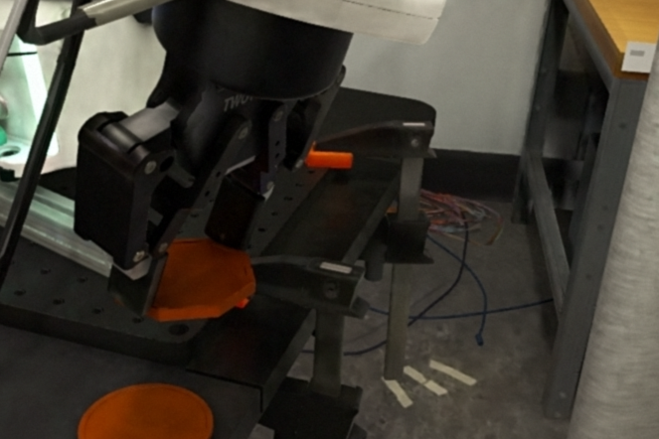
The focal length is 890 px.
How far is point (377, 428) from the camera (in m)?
1.740
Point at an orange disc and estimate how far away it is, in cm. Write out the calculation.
Pixel: (144, 437)
Endpoints: (78, 429), (212, 429)
Size in pixels = 212 − 78 = 134 px
Real size ≈ 6.6 cm
Distance from the camera = focal length × real size ÷ size in pixels = 890 × 6.6 ÷ 134 = 43.8 cm
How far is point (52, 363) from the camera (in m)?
0.494
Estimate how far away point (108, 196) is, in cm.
32.2
